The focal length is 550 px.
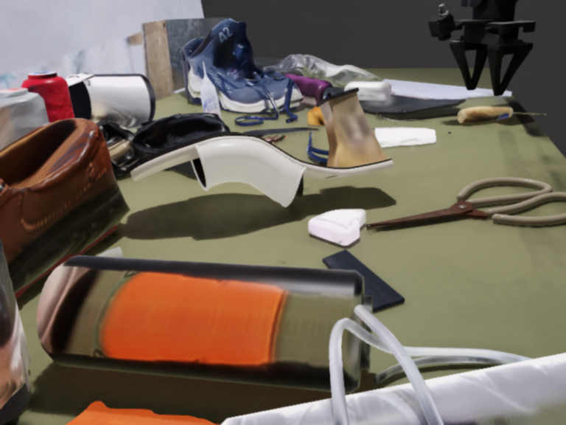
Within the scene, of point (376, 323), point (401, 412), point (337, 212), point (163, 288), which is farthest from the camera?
point (337, 212)

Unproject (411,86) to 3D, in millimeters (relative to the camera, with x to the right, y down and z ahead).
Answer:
(266, -260, 1138)

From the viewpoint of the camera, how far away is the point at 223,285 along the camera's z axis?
0.901 feet

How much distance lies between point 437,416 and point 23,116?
0.492 meters

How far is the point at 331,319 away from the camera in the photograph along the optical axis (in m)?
0.257

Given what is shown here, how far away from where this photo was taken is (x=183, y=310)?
271mm

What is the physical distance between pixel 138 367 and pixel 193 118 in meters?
0.445

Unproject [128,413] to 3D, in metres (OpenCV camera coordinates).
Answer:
(-0.077, 0.100, 0.274)

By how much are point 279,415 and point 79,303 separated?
0.138 m

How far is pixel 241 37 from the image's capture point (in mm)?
969

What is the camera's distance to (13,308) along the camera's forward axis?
28.5 centimetres

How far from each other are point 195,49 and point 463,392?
99.8cm

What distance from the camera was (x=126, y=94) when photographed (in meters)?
0.723

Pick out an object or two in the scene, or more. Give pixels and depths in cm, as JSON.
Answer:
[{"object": "large dark grey sheet", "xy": [404, 102], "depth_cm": 97.6}, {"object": "white high heeled shoe", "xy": [211, 160], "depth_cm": 46.1}, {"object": "wooden tool handle", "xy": [478, 112], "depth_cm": 81.5}]

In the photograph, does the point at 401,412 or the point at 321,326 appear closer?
the point at 401,412

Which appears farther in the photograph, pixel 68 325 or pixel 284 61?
pixel 284 61

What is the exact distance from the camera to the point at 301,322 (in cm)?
25.9

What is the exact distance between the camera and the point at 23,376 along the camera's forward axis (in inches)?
11.01
